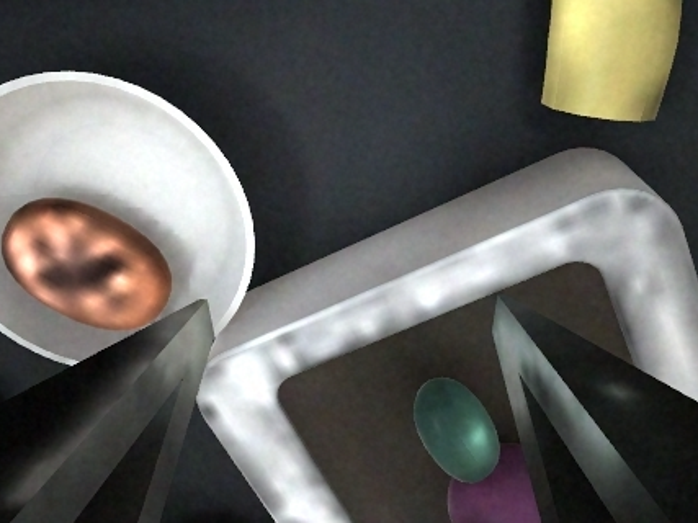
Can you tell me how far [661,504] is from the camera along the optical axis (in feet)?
0.248

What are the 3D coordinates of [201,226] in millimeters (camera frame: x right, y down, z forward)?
(-51, -12, 246)

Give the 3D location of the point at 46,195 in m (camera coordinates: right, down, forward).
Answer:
(-0.103, -0.022, 0.244)

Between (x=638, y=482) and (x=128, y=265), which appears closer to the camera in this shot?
(x=638, y=482)

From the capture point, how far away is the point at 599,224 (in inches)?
7.71

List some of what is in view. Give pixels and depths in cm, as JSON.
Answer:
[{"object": "brown food", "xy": [87, 254], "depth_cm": 22.9}]

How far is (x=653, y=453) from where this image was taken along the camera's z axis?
0.084m

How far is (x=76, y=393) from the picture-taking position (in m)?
0.102

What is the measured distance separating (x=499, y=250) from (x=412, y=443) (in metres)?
0.074

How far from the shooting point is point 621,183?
0.196 metres

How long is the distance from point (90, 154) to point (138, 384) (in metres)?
0.151

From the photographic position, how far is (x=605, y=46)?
188 millimetres

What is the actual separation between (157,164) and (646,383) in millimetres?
181

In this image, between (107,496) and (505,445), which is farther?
(505,445)

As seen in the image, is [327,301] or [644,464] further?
[327,301]

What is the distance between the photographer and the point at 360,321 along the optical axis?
212 mm

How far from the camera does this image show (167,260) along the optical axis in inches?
9.94

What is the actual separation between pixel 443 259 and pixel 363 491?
91 mm
